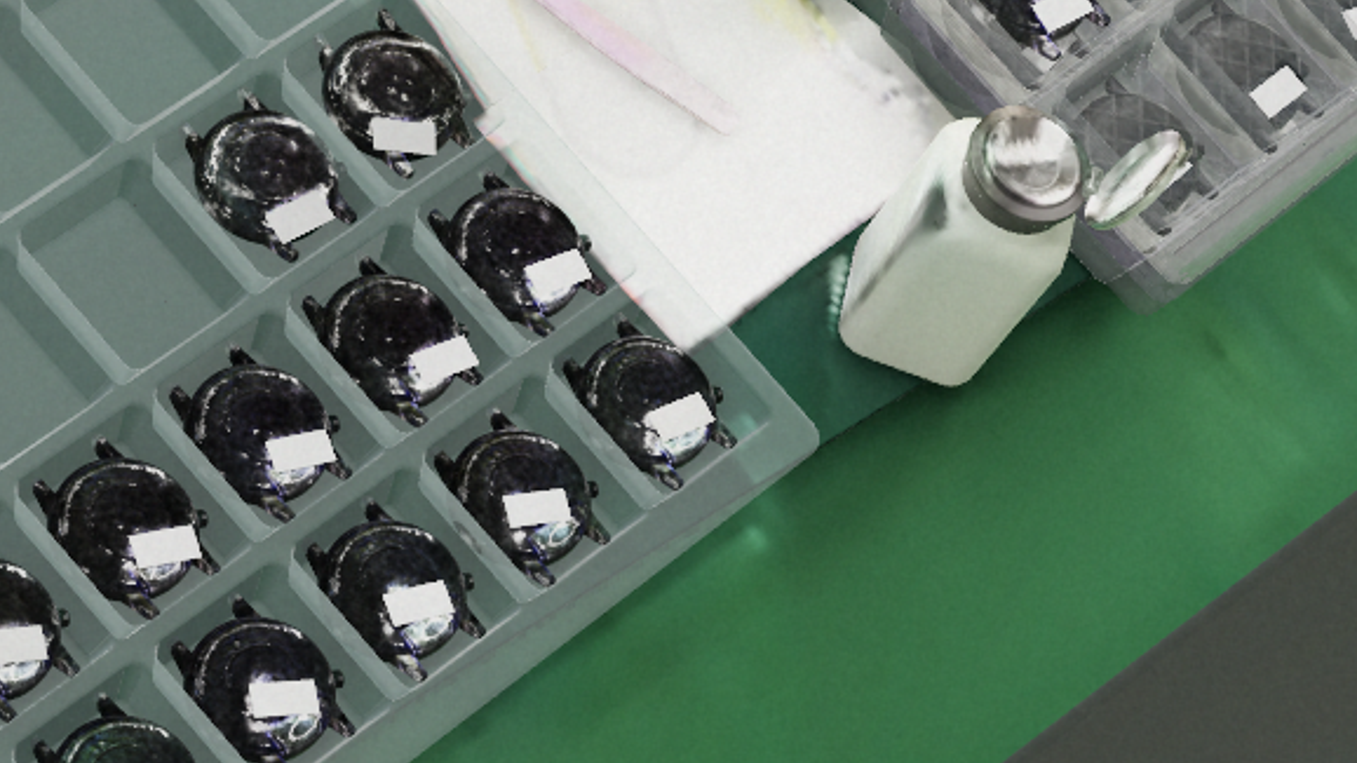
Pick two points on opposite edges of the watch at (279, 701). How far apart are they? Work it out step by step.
Actual size ~ 4.5 cm
Opposite edges: (215, 627), (316, 744)
Apparent size = sqrt((316 - 215)**2 + (744 - 627)**2) = 155 px
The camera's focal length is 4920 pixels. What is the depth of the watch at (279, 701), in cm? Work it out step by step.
Depth = focal length * actual size / apparent size = 4920 * 4.5 / 155 = 142.8 cm
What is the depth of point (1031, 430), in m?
1.577
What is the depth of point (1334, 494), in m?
1.605
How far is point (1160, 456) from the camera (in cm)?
158.9
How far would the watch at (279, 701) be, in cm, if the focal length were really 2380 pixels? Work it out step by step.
Depth = focal length * actual size / apparent size = 2380 * 4.5 / 155 = 69.1 cm
